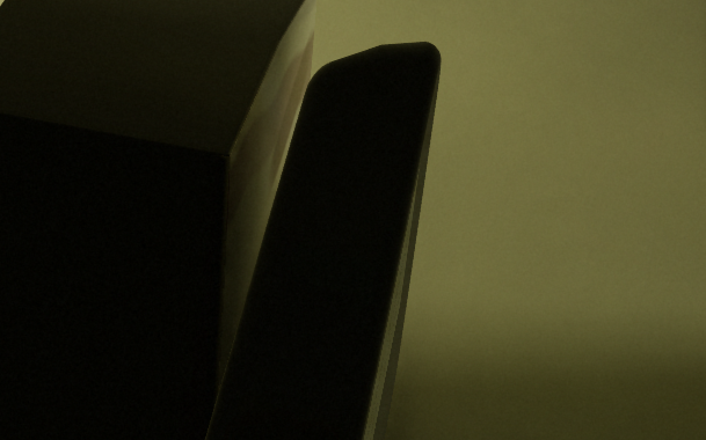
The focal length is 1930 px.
real distance point column 43, row 301 to the black rounded slab @ column 351, row 209 - 4 in.
real distance point column 504, row 373 to point column 684, row 136 - 6 in.
real distance point column 266, row 295 to point column 267, row 177 - 4 in.
real distance point column 603, row 67 to point column 75, row 137 - 13 in.
measured depth of the black rounded slab @ column 351, row 209 - 18 in.
